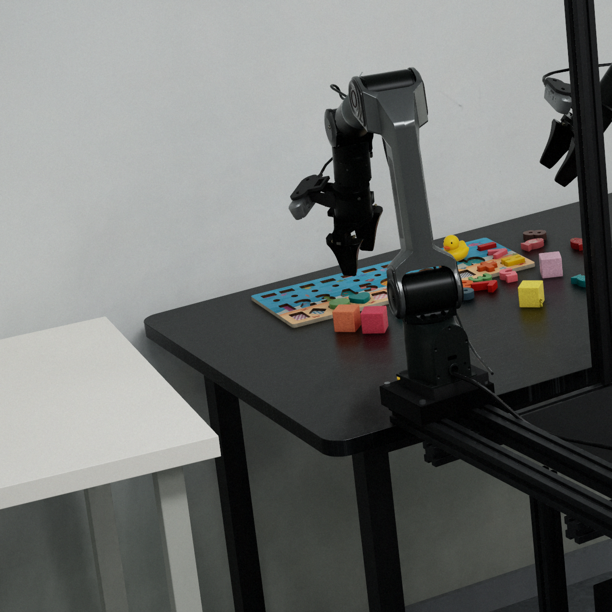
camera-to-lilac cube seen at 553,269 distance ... 13.3 feet
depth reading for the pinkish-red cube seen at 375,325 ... 12.8 feet
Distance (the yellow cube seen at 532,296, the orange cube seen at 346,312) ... 1.0 feet
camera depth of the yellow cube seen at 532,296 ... 12.9 feet
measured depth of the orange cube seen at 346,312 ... 12.8 feet
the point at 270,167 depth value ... 13.6 feet
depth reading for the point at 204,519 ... 14.0 feet
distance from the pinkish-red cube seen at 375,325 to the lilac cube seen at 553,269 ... 1.1 feet
